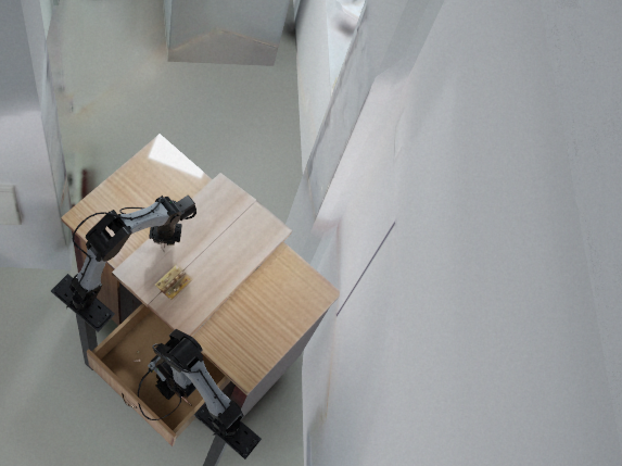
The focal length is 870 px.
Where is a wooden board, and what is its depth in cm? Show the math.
Position in the image: (211, 290)
Edge pixels: (166, 324), (274, 216)
Span in the image = √((274 - 166)² + (324 - 216)²) = 153 px
Real span ≈ 54.3 cm
Distance = focal length · real span / span in the image = 870 · 54.3 / 153 = 308.8 cm
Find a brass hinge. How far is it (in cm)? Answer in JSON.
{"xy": [176, 286], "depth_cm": 291.6}
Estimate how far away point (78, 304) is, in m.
2.791
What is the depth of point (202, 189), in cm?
308.9
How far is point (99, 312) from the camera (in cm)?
284.2
